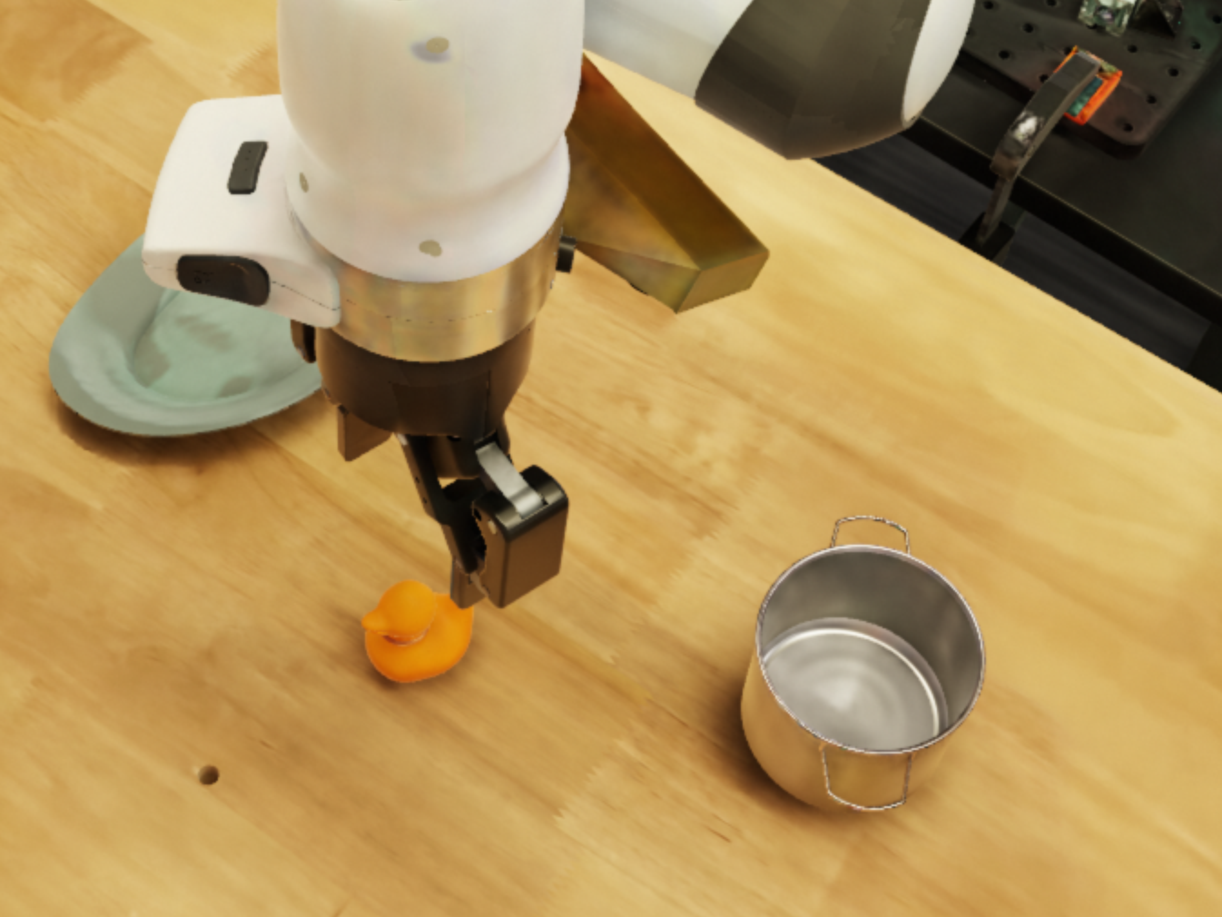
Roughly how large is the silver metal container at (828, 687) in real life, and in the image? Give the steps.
Actual size ≈ 11.1 cm
Edge pixels: (762, 766), (951, 584)
Apparent size = √((951 − 762)² + (766 − 584)²) = 262 px
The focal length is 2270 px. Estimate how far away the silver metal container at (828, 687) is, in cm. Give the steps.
Distance = focal length × actual size / apparent size = 2270 × 11.1 / 262 = 96.2 cm
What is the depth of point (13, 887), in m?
0.920
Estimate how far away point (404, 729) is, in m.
0.972
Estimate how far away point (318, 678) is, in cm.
98.3
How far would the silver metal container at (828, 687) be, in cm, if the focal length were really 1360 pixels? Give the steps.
Distance = focal length × actual size / apparent size = 1360 × 11.1 / 262 = 57.6 cm
